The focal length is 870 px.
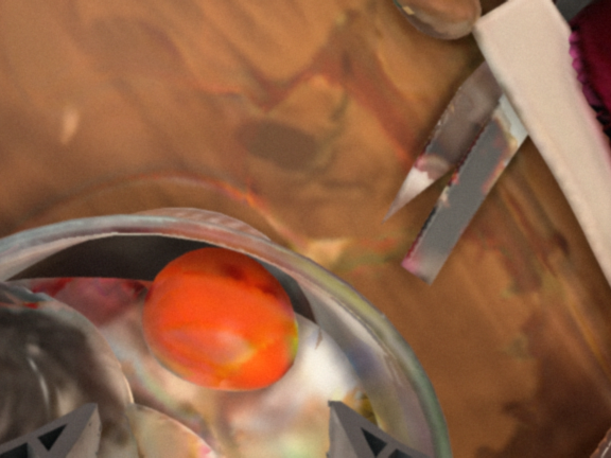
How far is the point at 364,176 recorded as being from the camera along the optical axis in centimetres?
23.3

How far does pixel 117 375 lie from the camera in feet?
0.517

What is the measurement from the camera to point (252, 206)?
232mm

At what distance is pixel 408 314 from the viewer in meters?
0.244

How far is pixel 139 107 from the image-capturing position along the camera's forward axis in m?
0.223

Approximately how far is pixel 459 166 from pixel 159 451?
11.0 cm

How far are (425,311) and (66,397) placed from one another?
124mm

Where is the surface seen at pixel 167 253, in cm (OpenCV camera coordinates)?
(-3.7, 0.7, 23.2)

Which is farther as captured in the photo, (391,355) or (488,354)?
(488,354)

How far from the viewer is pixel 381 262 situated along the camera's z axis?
0.240 metres

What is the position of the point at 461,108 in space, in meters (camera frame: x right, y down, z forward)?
(0.040, -0.031, 0.224)

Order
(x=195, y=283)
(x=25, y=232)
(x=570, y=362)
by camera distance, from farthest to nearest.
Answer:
(x=570, y=362) > (x=195, y=283) > (x=25, y=232)

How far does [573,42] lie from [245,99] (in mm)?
81

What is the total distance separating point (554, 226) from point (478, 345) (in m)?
0.039

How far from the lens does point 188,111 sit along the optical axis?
0.224 metres

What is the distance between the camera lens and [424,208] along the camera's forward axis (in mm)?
237

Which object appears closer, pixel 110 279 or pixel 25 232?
pixel 25 232

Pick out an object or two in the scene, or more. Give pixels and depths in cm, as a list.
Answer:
- small orange ball (231, 296): 16.3 cm
